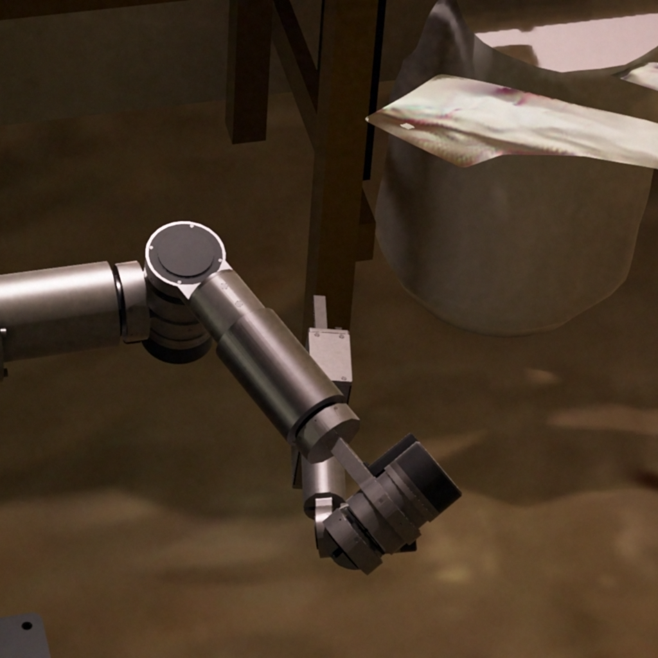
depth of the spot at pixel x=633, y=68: 3.3 m
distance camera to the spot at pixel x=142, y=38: 4.0 m
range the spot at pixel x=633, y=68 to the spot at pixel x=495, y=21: 0.2 m
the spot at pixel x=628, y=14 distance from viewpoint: 3.4 m
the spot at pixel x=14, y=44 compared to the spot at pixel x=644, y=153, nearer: the spot at pixel x=644, y=153
